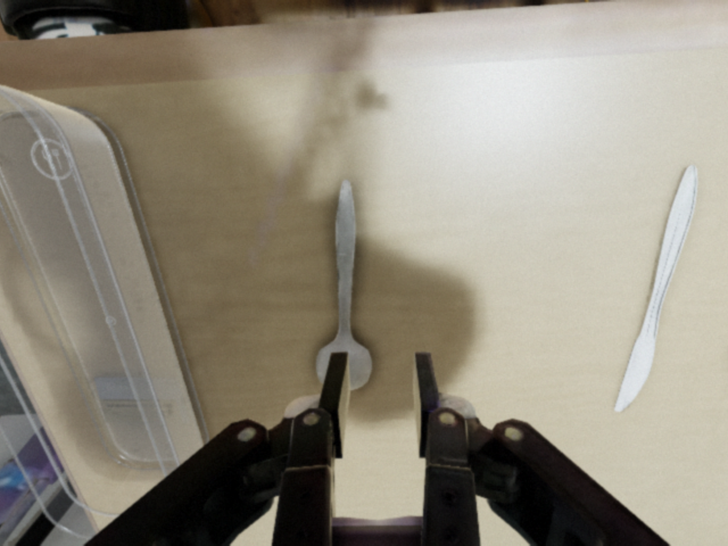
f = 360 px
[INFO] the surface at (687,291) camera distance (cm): 21
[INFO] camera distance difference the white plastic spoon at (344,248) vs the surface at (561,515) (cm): 12
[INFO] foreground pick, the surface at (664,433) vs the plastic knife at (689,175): plastic knife at (689,175)
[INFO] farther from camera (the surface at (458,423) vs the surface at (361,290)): surface at (361,290)
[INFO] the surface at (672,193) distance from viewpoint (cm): 19
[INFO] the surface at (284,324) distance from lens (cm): 23
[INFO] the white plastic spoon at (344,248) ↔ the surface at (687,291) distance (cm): 21
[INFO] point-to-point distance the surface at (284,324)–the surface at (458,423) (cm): 15
